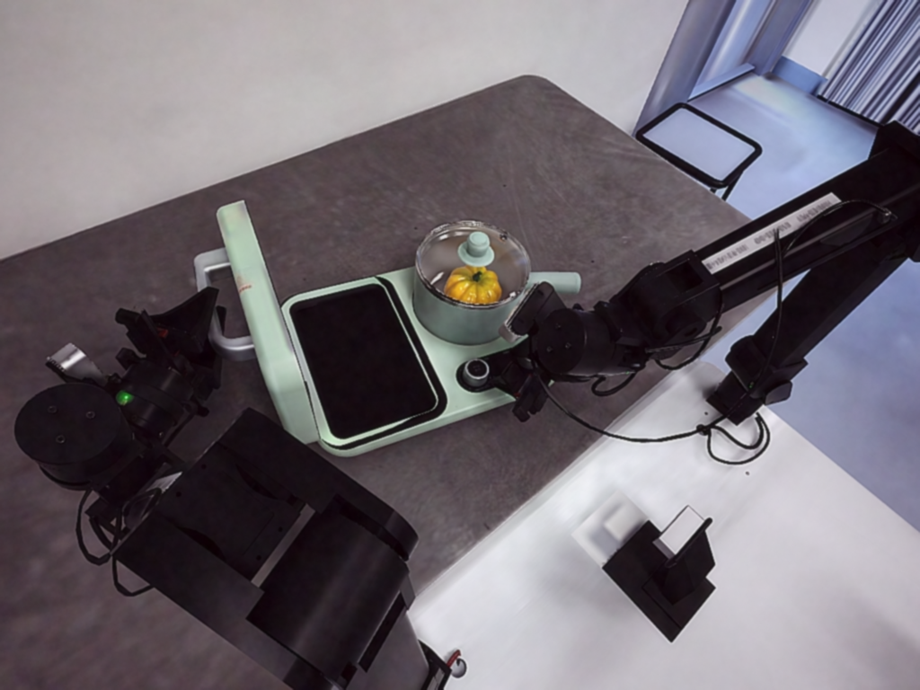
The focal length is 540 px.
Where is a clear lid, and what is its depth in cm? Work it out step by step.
Position in the image: (475, 267)
Edges: (417, 263), (529, 263)
Size in the image = 529 - 417 = 112 px
True size: about 15.5 cm
Distance from the camera = focal length * true size / size in the image = 540 * 15.5 / 112 = 74.7 cm
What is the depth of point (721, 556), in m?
0.689
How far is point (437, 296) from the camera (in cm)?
70.8
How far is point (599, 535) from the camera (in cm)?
69.0
